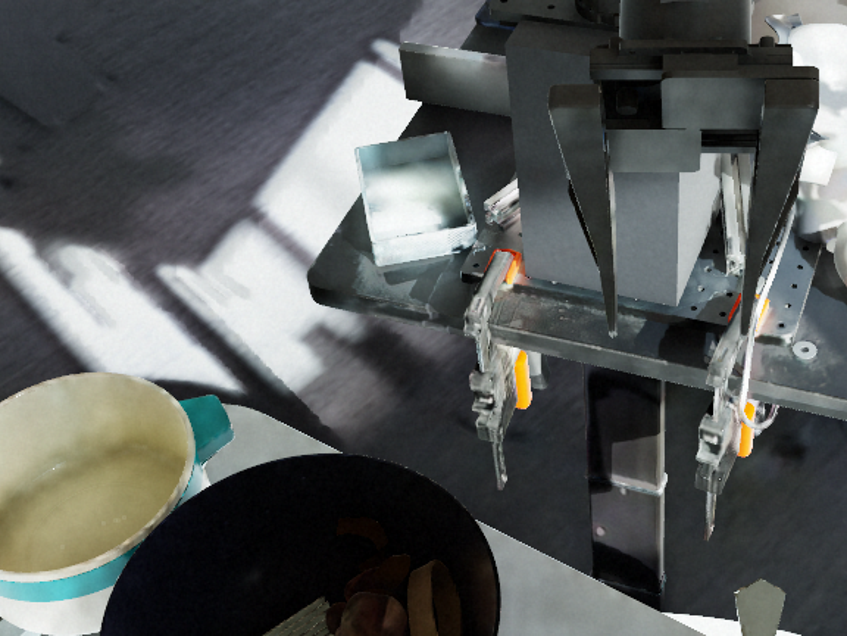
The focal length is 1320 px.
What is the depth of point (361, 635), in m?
0.58
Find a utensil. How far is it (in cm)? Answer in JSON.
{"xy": [765, 608], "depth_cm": 56.9}
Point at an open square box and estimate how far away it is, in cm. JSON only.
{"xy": [405, 199], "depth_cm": 130.0}
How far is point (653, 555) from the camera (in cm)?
144.8
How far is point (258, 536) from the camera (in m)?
0.63
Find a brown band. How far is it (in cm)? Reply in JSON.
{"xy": [422, 595], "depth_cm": 58.7}
